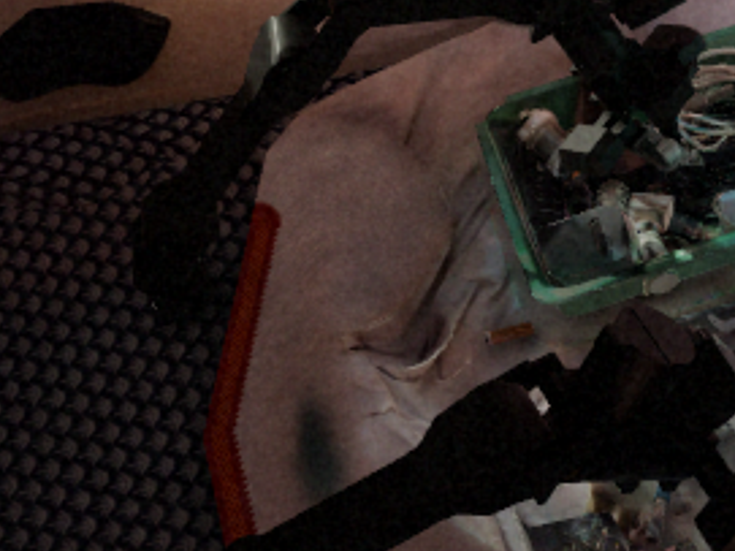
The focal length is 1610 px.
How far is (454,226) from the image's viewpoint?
1.752 meters

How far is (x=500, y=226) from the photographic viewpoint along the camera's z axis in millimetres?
1761

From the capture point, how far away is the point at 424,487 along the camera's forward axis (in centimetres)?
104.1

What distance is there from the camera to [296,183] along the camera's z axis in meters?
1.842

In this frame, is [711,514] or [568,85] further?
[568,85]

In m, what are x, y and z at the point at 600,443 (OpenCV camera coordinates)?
(0.151, 0.109, 1.039)

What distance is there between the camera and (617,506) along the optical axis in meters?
1.521

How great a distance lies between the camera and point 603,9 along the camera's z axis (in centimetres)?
147.9

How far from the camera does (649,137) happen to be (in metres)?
1.639

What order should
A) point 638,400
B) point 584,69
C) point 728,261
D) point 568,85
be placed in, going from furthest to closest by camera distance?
point 568,85 > point 728,261 > point 584,69 > point 638,400

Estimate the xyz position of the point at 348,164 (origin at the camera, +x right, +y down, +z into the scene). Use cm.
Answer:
(-2.1, -12.7, 184.0)

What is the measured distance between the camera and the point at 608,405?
105.0 centimetres

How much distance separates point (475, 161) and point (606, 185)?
189 millimetres

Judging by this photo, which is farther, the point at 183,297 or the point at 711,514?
the point at 183,297

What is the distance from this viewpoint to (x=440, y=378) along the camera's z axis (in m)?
1.634

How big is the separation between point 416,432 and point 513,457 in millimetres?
505

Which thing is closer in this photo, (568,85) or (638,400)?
(638,400)

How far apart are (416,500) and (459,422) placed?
58mm

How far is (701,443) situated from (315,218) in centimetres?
77.7

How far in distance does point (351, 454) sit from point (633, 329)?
0.520m

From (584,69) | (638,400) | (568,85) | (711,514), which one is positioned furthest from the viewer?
(568,85)

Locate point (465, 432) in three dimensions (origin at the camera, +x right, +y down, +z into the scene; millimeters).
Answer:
(63, 102, 1047)

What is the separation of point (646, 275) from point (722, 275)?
109 mm
